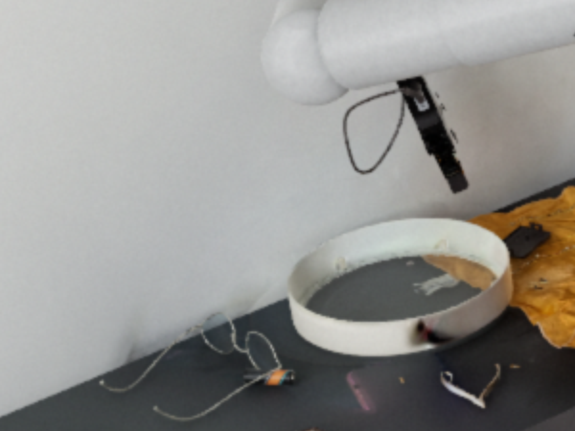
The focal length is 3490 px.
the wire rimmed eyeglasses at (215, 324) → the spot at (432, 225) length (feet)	0.9
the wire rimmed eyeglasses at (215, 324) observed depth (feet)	11.1
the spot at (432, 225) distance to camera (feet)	11.5
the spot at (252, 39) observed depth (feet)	11.2
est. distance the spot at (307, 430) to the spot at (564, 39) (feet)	1.7
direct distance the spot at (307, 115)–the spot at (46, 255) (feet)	1.0
